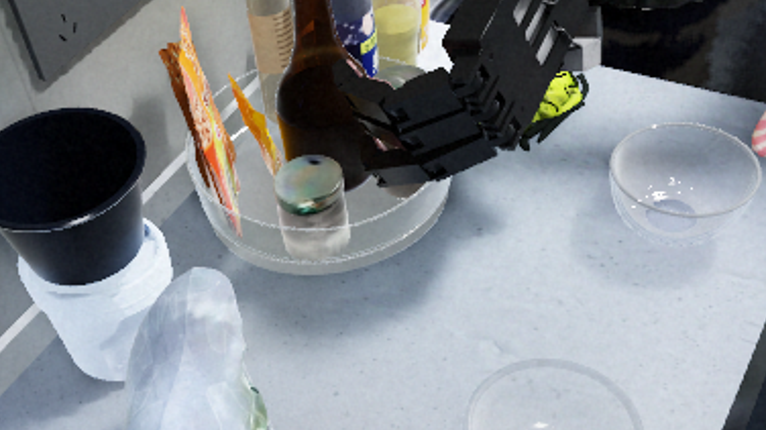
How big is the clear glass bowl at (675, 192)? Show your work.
Actual size ≈ 12.7 cm
Opposite edges: (611, 184), (759, 184)
Size in the image = 759 - 611 = 148 px
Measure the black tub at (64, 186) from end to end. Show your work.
Actual size ≈ 15.1 cm
Opposite edges: (10, 124), (138, 252)
Size in the image = sqrt((138 - 10)^2 + (252 - 124)^2) = 181 px
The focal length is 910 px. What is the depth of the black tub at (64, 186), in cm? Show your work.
Distance = focal length * actual size / size in the image = 910 * 15.1 / 181 = 75.9 cm
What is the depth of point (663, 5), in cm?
111.4
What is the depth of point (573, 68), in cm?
80.9
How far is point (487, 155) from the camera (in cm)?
77.6
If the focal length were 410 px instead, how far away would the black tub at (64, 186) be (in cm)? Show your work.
Distance = focal length * actual size / size in the image = 410 * 15.1 / 181 = 34.2 cm
